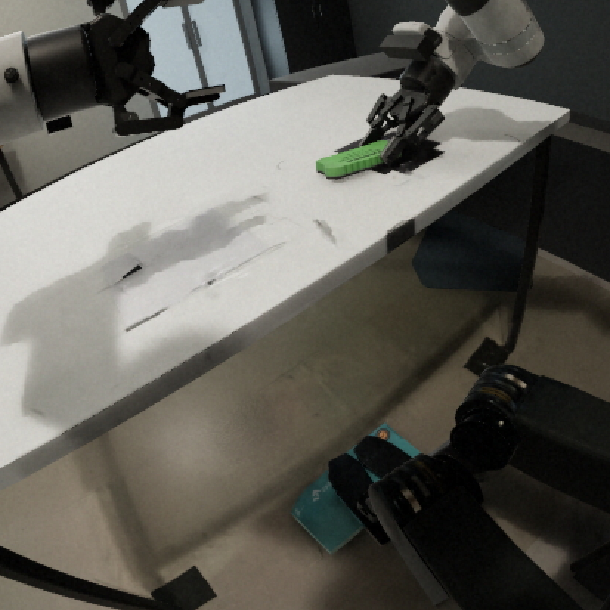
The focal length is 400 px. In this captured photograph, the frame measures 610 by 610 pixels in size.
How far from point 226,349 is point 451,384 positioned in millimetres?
941

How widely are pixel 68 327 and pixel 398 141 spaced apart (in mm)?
478

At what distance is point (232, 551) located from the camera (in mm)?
833

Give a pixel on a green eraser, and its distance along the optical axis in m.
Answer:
[372, 160], 0.524 m

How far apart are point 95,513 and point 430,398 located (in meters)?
1.009

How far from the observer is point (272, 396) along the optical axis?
3.882 feet

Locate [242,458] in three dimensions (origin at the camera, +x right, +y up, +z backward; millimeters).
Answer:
(-162, -424, -1034)

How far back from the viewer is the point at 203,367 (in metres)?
0.331

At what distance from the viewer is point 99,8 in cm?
22.8

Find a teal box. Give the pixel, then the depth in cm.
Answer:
(316, 516), 85.0 cm

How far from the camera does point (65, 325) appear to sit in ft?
1.226

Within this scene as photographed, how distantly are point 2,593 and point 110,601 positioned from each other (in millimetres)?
670

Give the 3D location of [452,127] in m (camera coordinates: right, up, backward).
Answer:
(0.272, 0.309, -0.632)

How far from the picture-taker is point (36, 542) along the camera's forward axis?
831 mm

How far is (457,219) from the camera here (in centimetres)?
173.9

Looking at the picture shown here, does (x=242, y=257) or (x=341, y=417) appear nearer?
(x=242, y=257)

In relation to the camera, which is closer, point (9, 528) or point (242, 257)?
point (242, 257)

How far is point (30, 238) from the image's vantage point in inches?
22.67

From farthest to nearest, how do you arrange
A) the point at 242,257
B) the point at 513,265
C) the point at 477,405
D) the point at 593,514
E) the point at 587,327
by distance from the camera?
the point at 513,265 → the point at 587,327 → the point at 593,514 → the point at 477,405 → the point at 242,257
